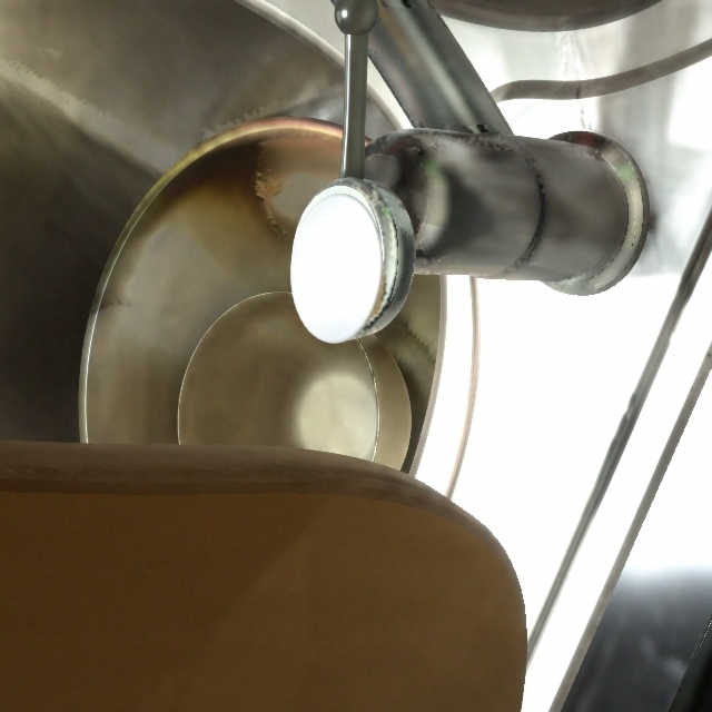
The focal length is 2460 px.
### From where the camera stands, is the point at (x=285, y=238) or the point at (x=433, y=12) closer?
the point at (x=433, y=12)

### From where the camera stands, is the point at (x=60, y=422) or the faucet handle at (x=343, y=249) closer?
the faucet handle at (x=343, y=249)

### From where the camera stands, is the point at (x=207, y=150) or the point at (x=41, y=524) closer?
the point at (x=41, y=524)

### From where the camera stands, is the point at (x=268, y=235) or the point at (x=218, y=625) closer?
the point at (x=218, y=625)

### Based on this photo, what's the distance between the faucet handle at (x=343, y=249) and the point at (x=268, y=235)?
approx. 37.3cm

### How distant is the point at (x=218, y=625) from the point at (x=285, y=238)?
approx. 51.5cm

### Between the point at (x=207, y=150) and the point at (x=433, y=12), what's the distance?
approx. 28.8cm

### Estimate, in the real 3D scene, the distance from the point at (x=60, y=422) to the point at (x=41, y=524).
approx. 59.8cm

